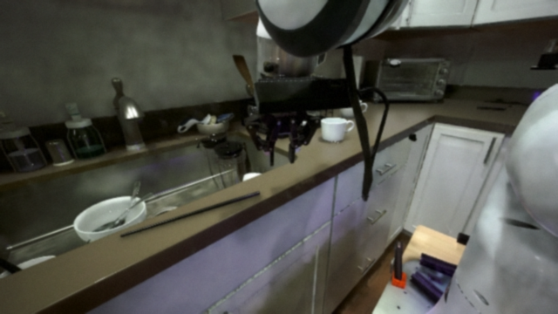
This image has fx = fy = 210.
- Tell me how far into the scene the brown wooden spatula at pixel 241,64 sits, measured from the camera. Answer in mm.
- approximately 832 mm
- Who's closer to the camera, the point at 270,133 or the drawer at pixel 352,230?
- the point at 270,133
- The drawer at pixel 352,230 is how far from the brown wooden spatula at pixel 241,64? Answer in mm.
- approximately 795 mm
- Can you tell how far the point at 521,59 is from the camera? Answer in mm.
- approximately 1271 mm
- At what distance from the camera does the point at 514,80 appear? Answer in mm.
- approximately 1315 mm
- Is the distance from the camera to the point at 444,7 smaller than the distance from the camera to the point at 473,71? Reply YES or NO.
- YES
- How far is the point at 184,54 from where the picture was taken? Answer in mm.
- approximately 833 mm
